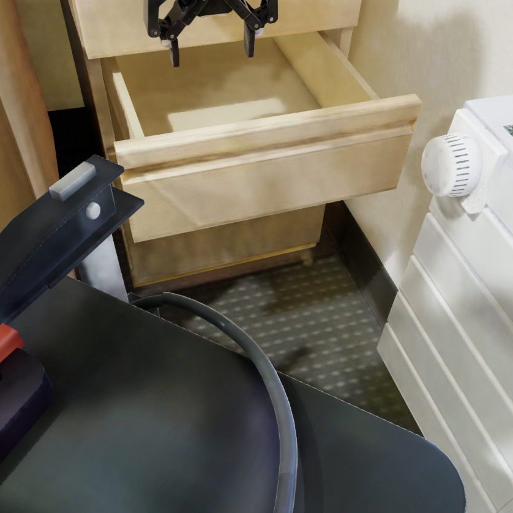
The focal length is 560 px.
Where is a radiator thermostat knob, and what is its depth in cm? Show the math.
Pixel: (453, 163)
Opposite edges: (448, 134), (456, 196)
Size in pixels = √((456 − 448)² + (196 − 134)²) = 63 px
Actual size ≈ 6.1 cm
Distance = focal length × actual size / size in pixels = 560 × 6.1 / 63 = 54.2 cm
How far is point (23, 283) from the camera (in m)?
0.186
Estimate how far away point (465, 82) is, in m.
0.751
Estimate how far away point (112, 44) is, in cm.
71.2
